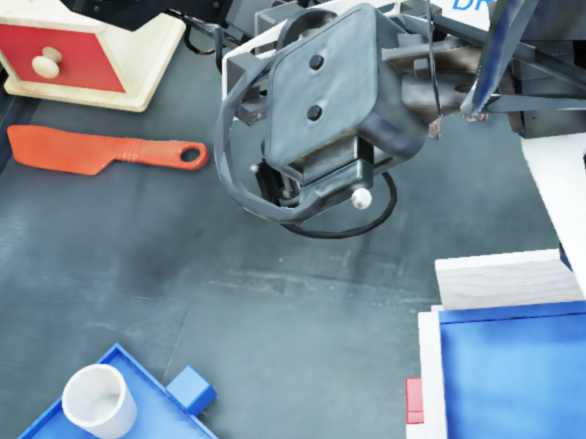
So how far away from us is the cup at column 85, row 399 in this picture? 0.681 m
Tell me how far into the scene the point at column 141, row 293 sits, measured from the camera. 0.746 m
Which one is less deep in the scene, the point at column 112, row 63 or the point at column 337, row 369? The point at column 337, row 369
